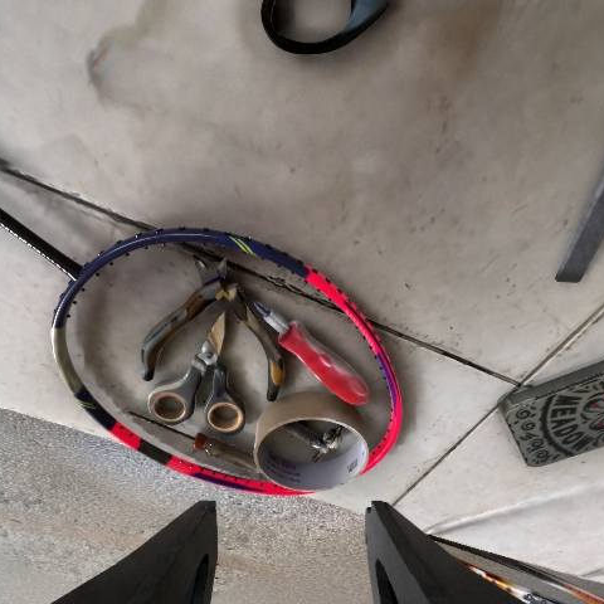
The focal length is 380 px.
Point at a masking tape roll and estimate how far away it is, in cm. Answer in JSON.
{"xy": [295, 480], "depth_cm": 29.9}
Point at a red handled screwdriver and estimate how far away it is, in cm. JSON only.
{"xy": [322, 356], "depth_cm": 23.8}
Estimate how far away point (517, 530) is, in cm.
36.5
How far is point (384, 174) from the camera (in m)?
0.20
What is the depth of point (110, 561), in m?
1.05
